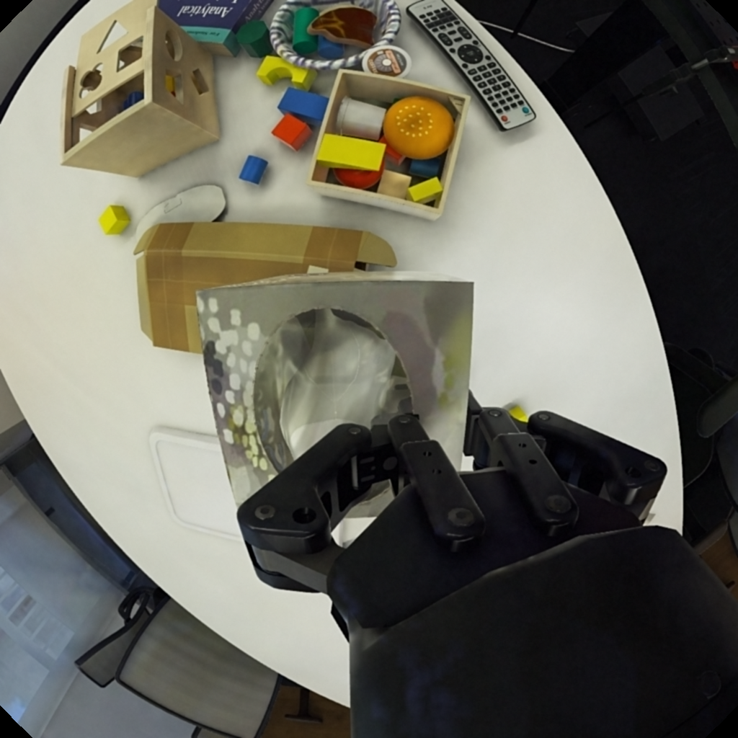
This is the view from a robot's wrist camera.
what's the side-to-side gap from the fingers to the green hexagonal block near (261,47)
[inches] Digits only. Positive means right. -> -5.8
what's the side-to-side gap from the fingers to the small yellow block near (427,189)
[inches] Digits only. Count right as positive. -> +1.2
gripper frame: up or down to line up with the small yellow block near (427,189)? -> up
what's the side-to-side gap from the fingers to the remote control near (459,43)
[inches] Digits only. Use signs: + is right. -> +3.1
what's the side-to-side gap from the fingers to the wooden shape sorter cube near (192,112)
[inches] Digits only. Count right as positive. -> -8.3
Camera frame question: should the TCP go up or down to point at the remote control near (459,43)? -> up
